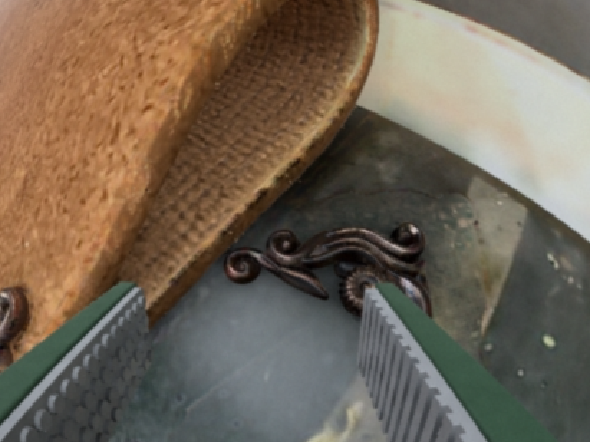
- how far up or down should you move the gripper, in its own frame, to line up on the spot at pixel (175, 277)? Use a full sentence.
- The TCP, moving up or down in gripper coordinates to center on the spot at pixel (175, 277), needs to go 2.4 cm down.
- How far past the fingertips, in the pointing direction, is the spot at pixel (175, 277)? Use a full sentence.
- The spot at pixel (175, 277) lies ahead of the gripper tips, along the gripper axis, by 10.6 cm.
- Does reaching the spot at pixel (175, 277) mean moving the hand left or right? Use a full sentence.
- With the gripper as reference, the spot at pixel (175, 277) sits to the left.
